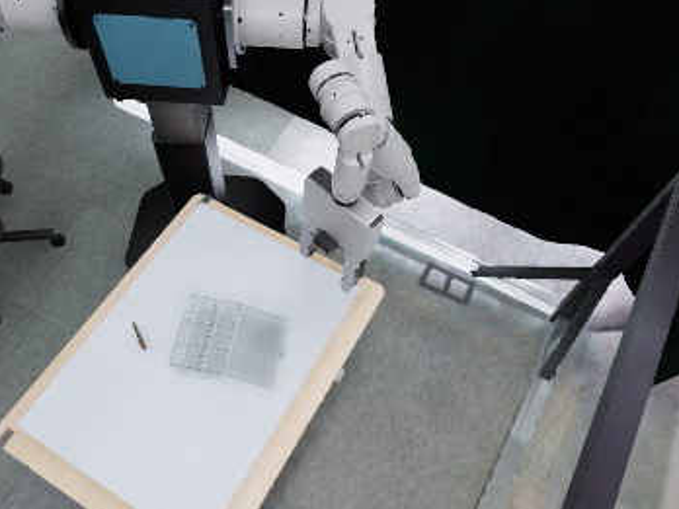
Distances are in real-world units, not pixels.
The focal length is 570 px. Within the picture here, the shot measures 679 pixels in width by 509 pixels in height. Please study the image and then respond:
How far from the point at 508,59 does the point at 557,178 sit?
0.49 meters

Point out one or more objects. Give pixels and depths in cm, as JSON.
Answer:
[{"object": "clear divided box", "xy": [233, 342], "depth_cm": 129.6}]

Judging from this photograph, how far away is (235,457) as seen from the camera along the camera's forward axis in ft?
3.95

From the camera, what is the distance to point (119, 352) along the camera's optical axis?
130.6 cm

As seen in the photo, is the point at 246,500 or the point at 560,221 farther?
the point at 560,221

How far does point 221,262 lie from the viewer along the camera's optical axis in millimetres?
1452

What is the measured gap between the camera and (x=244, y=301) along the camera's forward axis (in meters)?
1.40

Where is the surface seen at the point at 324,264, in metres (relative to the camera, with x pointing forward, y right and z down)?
(1.505, -0.041, 0.027)

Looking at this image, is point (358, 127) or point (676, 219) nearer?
point (358, 127)

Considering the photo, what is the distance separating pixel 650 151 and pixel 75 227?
2056mm

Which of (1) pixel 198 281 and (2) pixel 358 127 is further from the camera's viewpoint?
(1) pixel 198 281

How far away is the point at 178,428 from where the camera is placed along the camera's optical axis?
1226 millimetres

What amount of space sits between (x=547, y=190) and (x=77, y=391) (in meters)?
1.70

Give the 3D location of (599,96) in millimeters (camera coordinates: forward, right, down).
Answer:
(1782, 764, -465)

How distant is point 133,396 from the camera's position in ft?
4.11

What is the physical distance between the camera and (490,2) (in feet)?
5.62

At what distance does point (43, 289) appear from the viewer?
2063 millimetres

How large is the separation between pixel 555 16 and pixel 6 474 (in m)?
2.12
